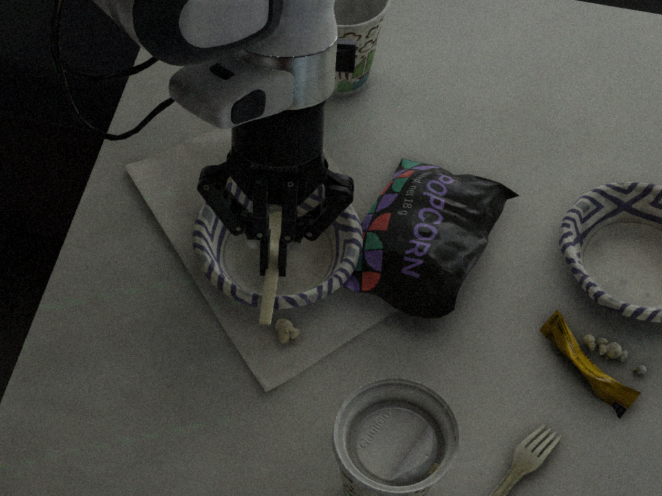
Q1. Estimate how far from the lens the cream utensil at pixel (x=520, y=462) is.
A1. approximately 1.061 metres

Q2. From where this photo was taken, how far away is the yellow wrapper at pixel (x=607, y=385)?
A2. approximately 1.102 metres

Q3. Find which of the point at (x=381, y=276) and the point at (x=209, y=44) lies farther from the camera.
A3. the point at (x=381, y=276)

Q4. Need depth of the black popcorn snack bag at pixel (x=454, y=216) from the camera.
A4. approximately 1.161 metres

